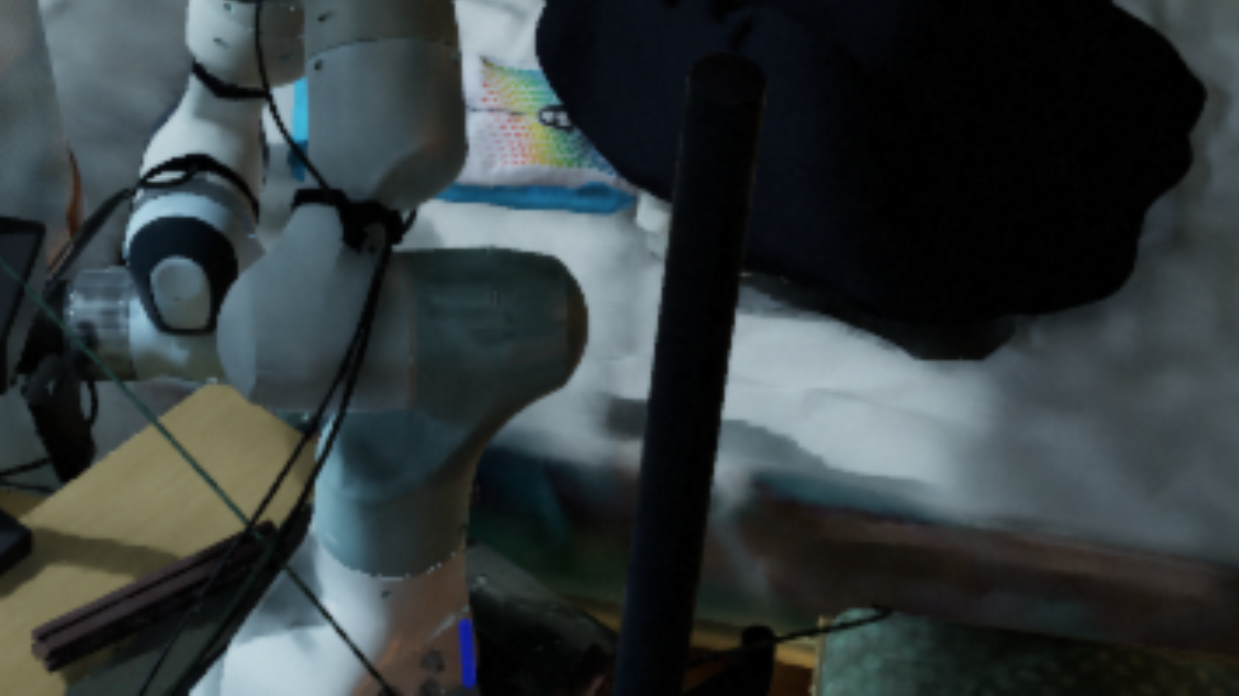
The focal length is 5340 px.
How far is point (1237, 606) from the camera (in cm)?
424.2
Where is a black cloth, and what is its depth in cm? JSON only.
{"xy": [953, 96], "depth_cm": 440.9}
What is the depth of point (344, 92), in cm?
368.6
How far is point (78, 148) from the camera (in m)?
4.52
